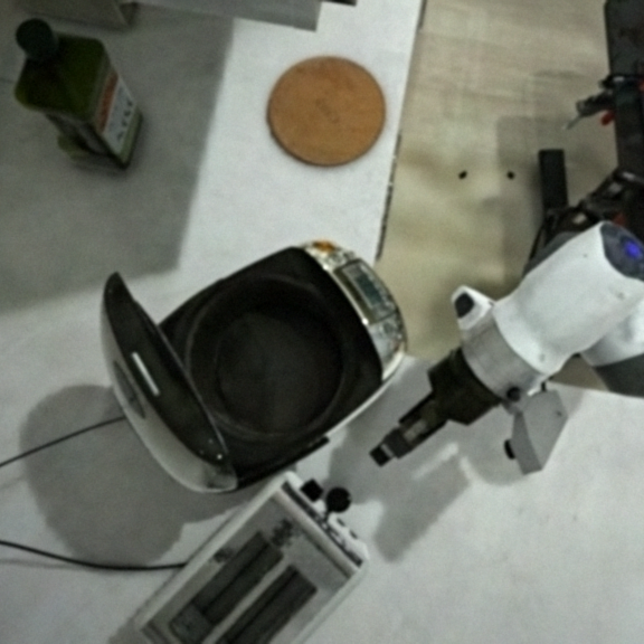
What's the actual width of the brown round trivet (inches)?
around 7.2 in

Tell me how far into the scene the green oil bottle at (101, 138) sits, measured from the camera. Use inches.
around 37.4 in

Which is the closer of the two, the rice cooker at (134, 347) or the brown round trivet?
the rice cooker

